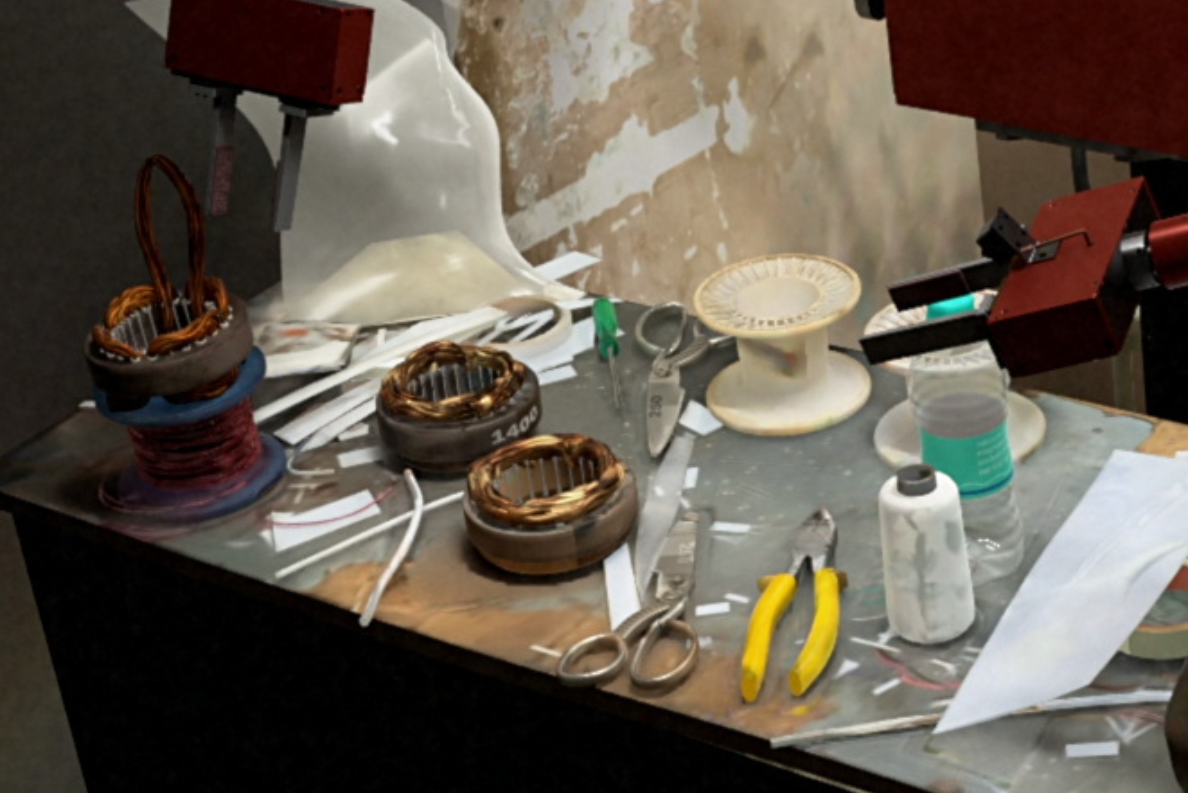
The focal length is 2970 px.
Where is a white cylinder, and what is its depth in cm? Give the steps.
Pixel: (913, 547)
Edge pixels: (918, 462), (933, 643)
Apparent span = √((933 − 918)² + (643 − 462)²) = 182 px
Actual span ≈ 13.1 cm
Depth = focal length × actual span / apparent span = 2970 × 13.1 / 182 = 213.8 cm
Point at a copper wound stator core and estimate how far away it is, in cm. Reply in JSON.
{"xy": [203, 328], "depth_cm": 235.2}
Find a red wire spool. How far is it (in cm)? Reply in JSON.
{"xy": [187, 446], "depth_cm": 239.8}
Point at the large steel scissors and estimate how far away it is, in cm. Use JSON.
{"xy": [664, 378], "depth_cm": 248.6}
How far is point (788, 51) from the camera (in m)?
3.09
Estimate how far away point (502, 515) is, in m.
2.24
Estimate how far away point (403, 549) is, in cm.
229.8
